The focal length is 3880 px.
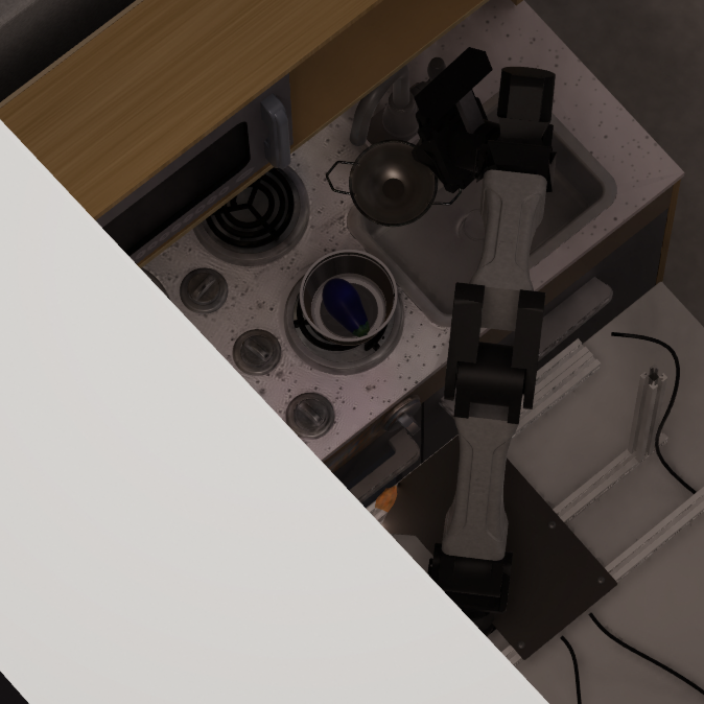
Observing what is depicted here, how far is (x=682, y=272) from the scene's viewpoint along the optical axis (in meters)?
4.992

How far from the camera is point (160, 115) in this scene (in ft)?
12.899

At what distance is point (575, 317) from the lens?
4472mm

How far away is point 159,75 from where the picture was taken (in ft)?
12.947

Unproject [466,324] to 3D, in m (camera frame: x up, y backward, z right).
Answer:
(0.028, -3.856, 0.114)

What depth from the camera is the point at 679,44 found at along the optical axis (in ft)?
16.720

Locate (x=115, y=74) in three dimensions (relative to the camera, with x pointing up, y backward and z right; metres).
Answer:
(0.283, -3.947, -0.241)

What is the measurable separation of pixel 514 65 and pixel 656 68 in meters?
0.688

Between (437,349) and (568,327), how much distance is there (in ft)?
0.703

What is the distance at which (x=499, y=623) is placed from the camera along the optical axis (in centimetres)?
415.1

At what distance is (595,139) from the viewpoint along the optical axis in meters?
4.402

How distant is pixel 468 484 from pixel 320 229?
0.511 metres

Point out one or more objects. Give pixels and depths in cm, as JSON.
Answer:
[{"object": "metal cookware", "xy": [404, 197], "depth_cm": 427.4}]

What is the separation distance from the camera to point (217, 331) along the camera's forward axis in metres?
4.332

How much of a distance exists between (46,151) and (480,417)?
515 millimetres
